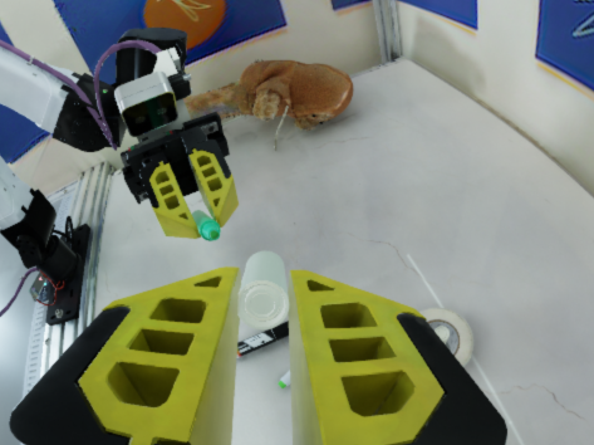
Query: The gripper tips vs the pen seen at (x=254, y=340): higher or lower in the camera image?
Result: higher
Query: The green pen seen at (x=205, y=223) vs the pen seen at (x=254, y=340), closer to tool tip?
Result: the green pen
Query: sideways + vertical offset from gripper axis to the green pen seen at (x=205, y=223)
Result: left: 4.6 cm, down: 7.0 cm
